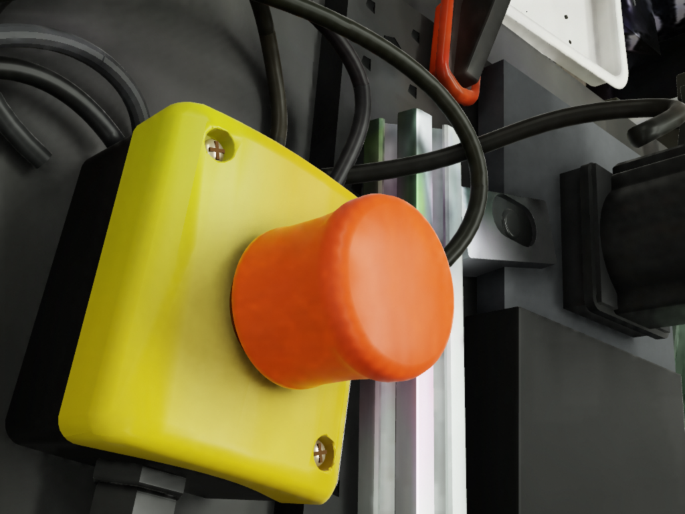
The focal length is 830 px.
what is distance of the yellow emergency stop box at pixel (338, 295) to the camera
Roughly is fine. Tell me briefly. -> Its depth is about 16 cm.
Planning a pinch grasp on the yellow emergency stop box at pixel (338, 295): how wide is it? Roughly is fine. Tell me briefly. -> About 5 cm across.
